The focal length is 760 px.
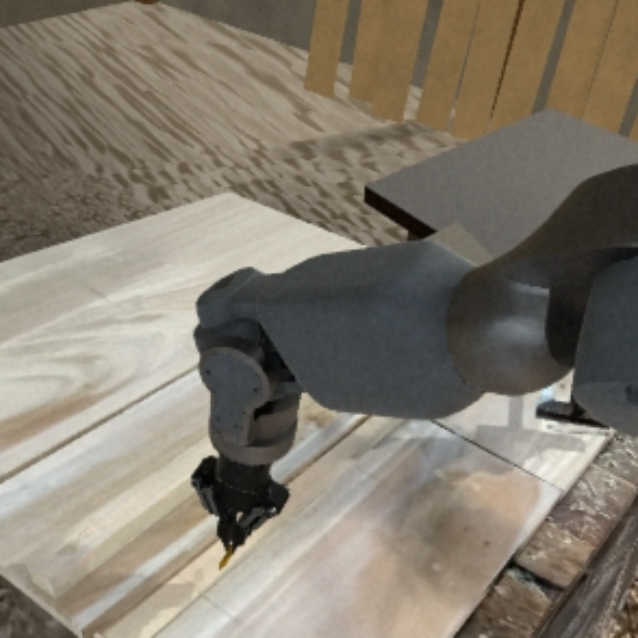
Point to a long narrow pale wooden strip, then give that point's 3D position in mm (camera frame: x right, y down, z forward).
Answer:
(176,487), at (-162, 195, 882)

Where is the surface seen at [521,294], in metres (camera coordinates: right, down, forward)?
(0.101, -0.012, 0.376)

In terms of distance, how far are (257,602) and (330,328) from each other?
46.0 cm

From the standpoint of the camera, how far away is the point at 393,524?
906mm

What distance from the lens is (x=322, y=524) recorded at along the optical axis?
90.4 centimetres

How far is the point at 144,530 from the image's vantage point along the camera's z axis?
86.2cm

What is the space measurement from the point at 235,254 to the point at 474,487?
24.79 inches

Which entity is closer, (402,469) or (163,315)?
(402,469)

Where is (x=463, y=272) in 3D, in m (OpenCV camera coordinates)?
(0.080, -0.025, 0.424)

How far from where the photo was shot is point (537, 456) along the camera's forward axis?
1.015 meters

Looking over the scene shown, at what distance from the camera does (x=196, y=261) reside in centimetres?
135.8

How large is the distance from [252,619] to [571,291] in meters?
0.569

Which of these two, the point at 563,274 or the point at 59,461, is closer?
the point at 563,274

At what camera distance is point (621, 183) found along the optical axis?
13.24 inches

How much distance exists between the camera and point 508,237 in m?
1.696

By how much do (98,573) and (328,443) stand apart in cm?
33.8

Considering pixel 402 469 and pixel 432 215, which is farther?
pixel 432 215

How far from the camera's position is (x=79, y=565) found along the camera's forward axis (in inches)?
31.34
